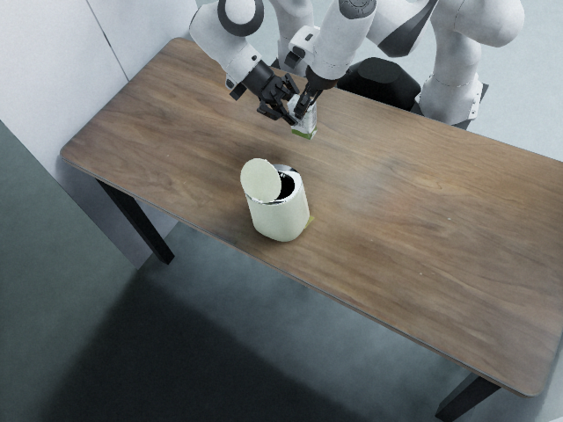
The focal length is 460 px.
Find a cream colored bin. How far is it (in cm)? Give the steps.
Position in the image: (280, 227)
Edges: (250, 211), (305, 195)
Size in pixels = sqrt((305 - 250)^2 + (211 - 195)^2) = 57 px
Real size ≈ 13.3 cm
Depth = focal length * real size / size in pixels = 460 * 13.3 / 57 = 107.3 cm
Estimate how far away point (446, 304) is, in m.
0.991
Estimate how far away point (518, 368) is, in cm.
90.7
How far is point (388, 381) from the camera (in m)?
1.626
